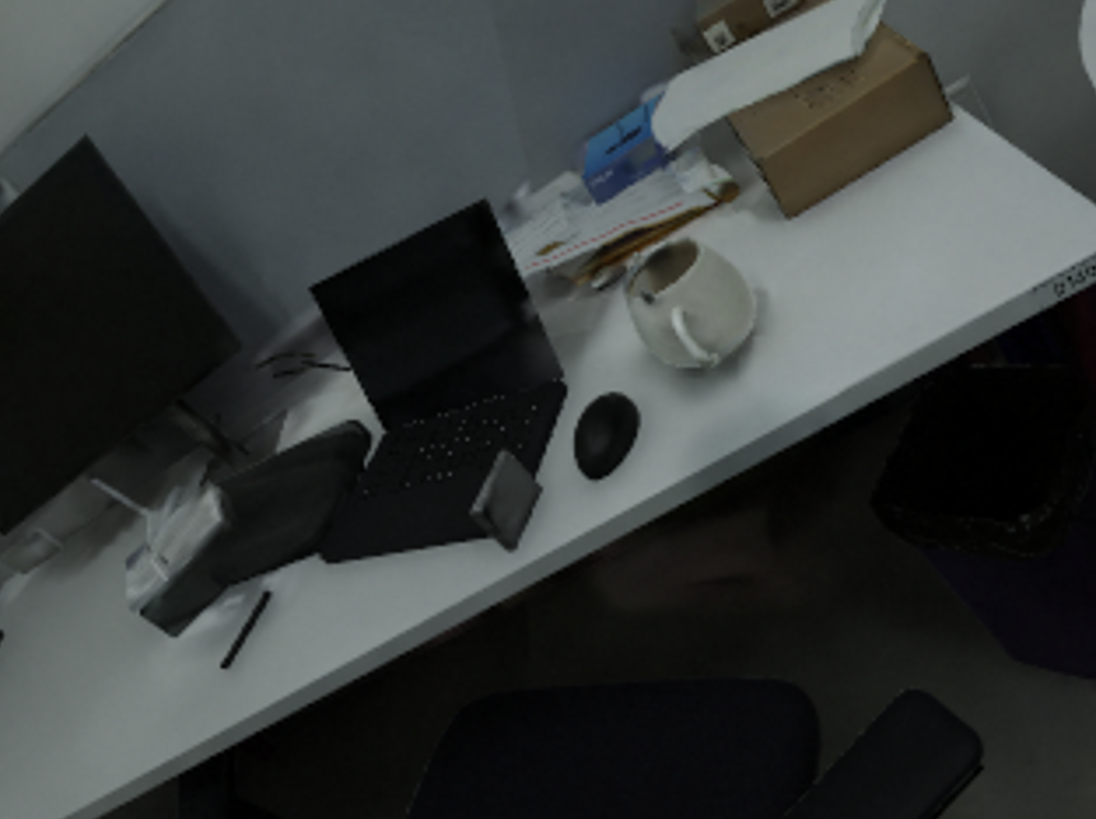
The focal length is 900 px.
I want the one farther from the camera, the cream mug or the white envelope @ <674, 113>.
The white envelope.
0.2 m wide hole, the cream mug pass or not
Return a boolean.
True
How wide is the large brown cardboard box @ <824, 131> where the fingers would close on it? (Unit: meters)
About 0.118 m.
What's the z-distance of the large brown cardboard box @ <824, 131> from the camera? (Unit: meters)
About 0.906 m.
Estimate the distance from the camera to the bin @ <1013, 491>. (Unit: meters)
About 1.231 m.
